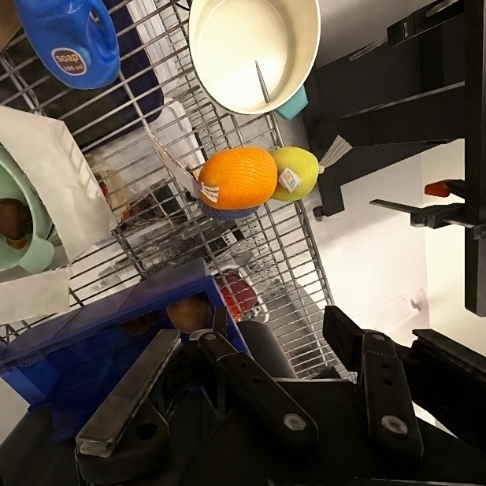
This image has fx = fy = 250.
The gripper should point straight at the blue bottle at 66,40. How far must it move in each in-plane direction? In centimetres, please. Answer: left 17, then up 21
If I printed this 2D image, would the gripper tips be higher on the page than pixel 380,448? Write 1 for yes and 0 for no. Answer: 1
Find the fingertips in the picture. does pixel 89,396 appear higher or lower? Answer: lower
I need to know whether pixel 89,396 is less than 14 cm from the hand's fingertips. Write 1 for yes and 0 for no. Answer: 0
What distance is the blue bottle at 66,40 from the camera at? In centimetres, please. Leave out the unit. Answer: 22
